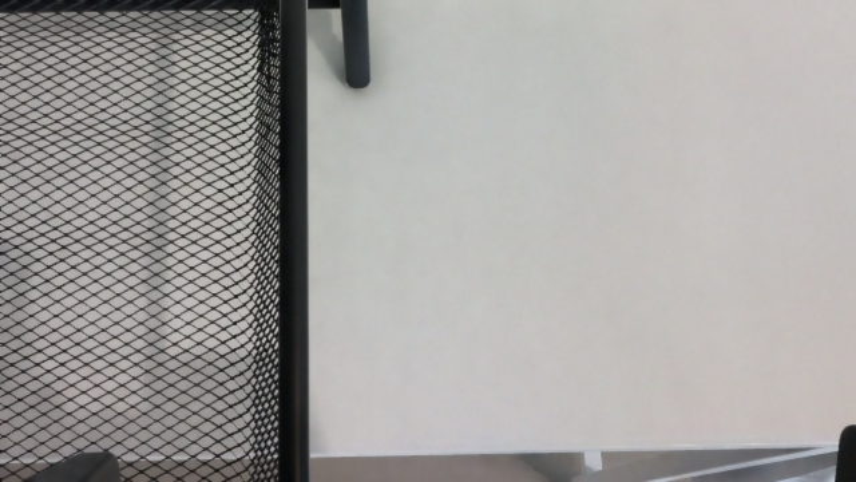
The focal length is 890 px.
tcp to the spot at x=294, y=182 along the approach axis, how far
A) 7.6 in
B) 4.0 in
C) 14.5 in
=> B)
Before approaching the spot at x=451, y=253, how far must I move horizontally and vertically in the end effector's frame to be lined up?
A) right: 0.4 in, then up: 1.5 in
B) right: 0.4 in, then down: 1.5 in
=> B)
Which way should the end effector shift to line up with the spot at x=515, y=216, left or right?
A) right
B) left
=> A)
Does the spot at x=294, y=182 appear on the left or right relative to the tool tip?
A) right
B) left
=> B)
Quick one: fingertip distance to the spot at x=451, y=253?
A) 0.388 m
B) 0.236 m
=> B)
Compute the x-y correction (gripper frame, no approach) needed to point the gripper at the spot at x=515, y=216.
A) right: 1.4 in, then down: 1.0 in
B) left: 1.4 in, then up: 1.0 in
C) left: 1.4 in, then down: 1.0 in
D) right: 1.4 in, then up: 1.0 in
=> A)
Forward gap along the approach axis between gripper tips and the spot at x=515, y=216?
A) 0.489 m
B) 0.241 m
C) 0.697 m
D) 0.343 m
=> B)
